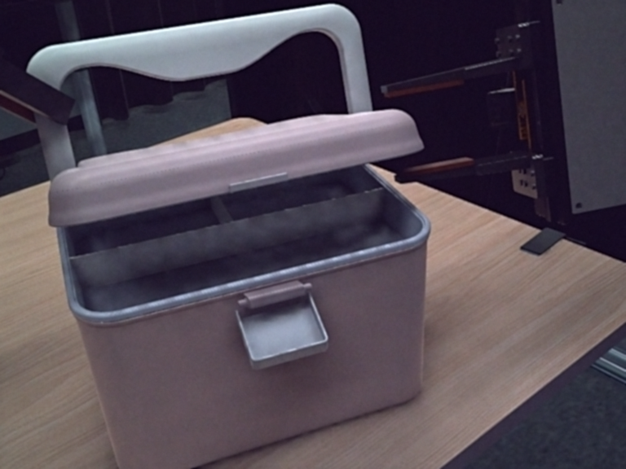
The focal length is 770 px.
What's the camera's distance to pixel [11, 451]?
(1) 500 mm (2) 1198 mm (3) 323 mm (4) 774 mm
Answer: 1
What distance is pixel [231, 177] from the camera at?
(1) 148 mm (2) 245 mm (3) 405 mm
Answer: 3
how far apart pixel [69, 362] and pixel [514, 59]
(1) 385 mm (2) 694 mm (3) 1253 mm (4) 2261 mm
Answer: 1
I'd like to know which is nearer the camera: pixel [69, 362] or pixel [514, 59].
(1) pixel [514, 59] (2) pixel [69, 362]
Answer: 1
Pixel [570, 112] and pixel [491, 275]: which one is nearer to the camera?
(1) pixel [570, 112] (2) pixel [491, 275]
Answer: 1
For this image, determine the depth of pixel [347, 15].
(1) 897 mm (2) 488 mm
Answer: 2
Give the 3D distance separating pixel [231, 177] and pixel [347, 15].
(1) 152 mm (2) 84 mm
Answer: 1
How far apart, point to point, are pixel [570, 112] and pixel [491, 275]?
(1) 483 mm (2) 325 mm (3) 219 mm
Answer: 3
